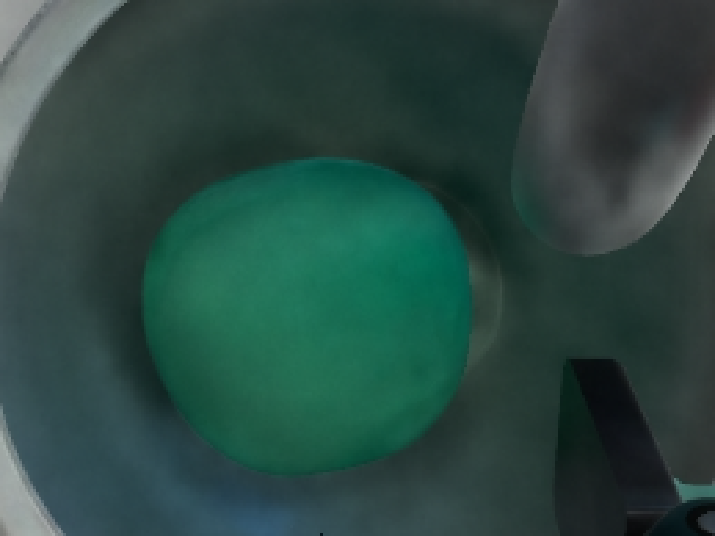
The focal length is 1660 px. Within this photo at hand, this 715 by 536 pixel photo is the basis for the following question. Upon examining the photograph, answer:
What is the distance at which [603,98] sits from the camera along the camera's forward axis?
0.158 metres

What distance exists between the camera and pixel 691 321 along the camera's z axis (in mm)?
333

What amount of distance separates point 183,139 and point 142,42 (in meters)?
0.030

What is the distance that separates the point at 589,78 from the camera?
15.8 cm

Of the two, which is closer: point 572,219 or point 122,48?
point 572,219

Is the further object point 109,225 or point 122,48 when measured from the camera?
point 109,225

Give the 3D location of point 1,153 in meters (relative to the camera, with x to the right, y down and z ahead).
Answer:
(-0.068, -0.022, 0.315)

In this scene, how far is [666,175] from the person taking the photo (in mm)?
168

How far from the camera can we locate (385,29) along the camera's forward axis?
0.350 metres

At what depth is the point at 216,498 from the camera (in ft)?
1.161

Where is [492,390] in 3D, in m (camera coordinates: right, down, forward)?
(0.030, 0.027, 0.366)

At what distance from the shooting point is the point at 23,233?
0.329 meters

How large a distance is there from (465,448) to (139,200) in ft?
0.291

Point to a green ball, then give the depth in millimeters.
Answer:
[321, 319], 315 millimeters

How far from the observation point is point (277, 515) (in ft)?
1.169

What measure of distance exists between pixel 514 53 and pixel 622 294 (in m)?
0.055

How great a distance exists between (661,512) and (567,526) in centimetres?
3.3
